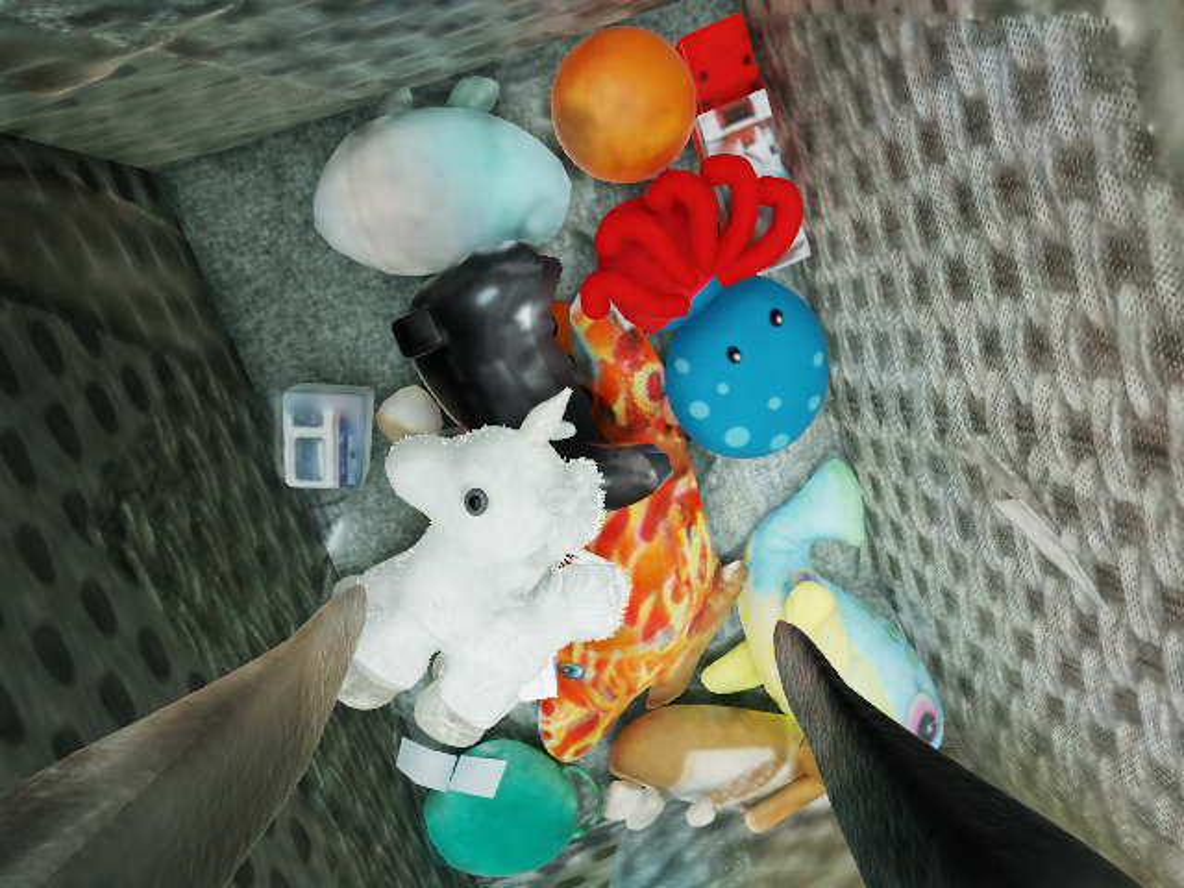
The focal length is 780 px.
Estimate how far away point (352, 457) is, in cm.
41.0
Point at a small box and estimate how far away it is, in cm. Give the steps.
Location: (339, 443)
Edge pixels: (328, 384), (328, 487)
Size in the image = 487 - 384 = 103 px
Actual size: about 5.4 cm
Depth = focal length * actual size / size in the image = 780 * 5.4 / 103 = 40.9 cm
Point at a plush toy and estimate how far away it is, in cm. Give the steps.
Location: (389, 193)
Edge pixels: (314, 207), (546, 146)
Size in the image = sqrt((546 - 314)^2 + (207 - 146)^2) = 240 px
Actual size: about 11.9 cm
Depth = focal length * actual size / size in the image = 780 * 11.9 / 240 = 38.7 cm
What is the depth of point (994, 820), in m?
0.092
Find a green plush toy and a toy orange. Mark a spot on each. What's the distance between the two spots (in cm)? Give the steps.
Green plush toy: pixel (483, 818), depth: about 45.2 cm
Toy orange: pixel (644, 102), depth: about 36.6 cm
Gap in the image plane: about 38.7 cm
Depth gap = 45.2 - 36.6 = 8.6 cm
Total distance = sqrt(gap in the image plane^2 + depth gap^2) = sqrt(38.7^2 + 8.6^2) = 39.6 cm
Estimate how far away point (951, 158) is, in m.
0.304
